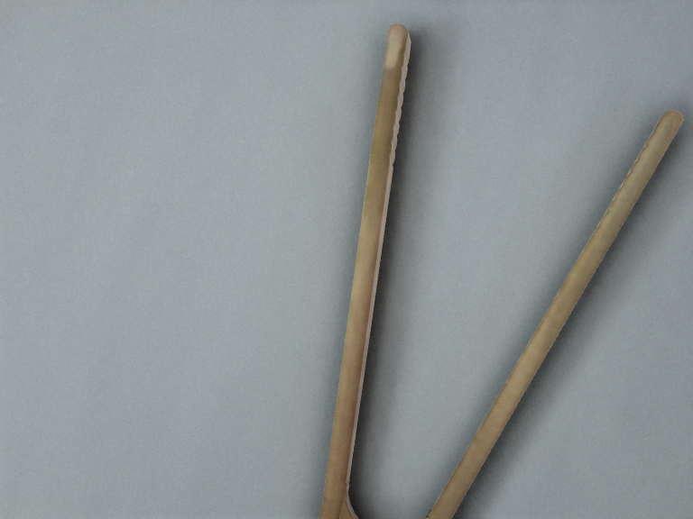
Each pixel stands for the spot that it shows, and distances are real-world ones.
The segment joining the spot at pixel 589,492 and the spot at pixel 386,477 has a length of 0.043 m.
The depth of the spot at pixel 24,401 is 0.320 m.
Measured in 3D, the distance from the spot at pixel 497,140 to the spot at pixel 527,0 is 0.033 m.
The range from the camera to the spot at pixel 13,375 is 0.321 m.
